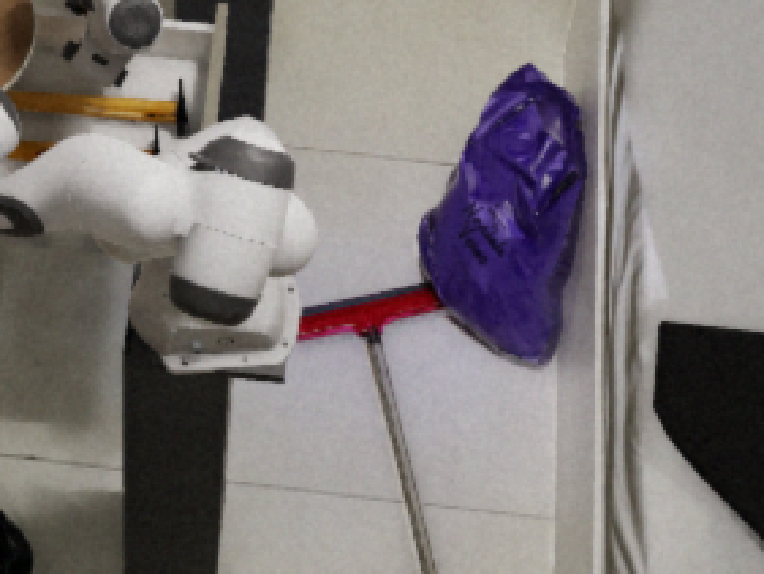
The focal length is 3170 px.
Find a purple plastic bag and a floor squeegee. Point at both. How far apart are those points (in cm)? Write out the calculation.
Purple plastic bag: at (517, 229), depth: about 486.7 cm
Floor squeegee: at (365, 308), depth: about 499.1 cm
Difference in the image plane: about 26.0 cm
Depth difference = 499.1 - 486.7 = 12.4 cm
Straight-line distance = sqrt(difference in the image plane^2 + depth difference^2) = sqrt(26.0^2 + 12.4^2) = 28.8 cm
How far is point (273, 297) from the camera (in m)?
4.082
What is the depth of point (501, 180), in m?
4.895
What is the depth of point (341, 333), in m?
4.989
